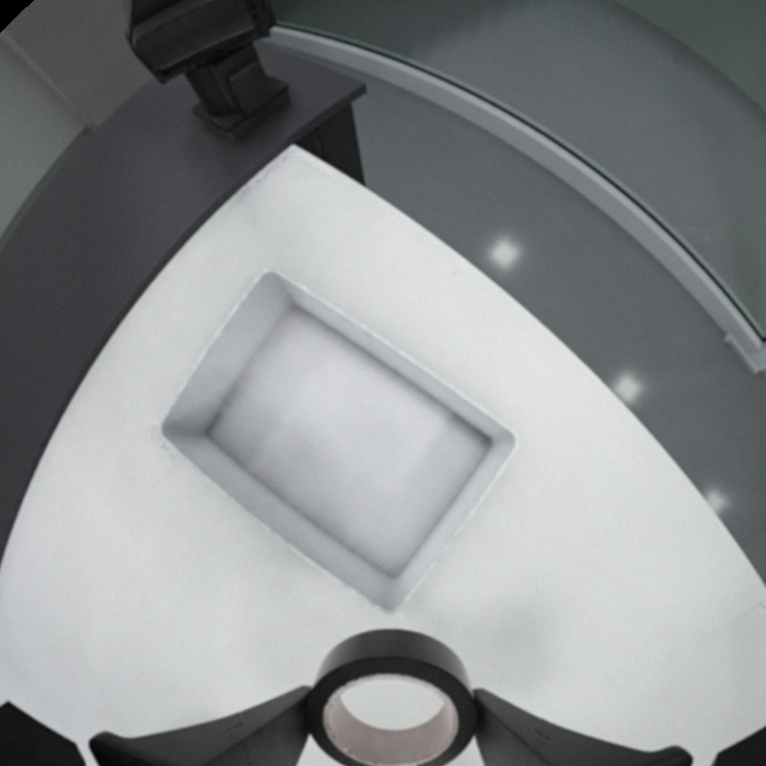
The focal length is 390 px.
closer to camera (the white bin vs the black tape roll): the black tape roll
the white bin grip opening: 11 centimeters
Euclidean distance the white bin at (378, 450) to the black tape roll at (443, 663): 14 centimeters
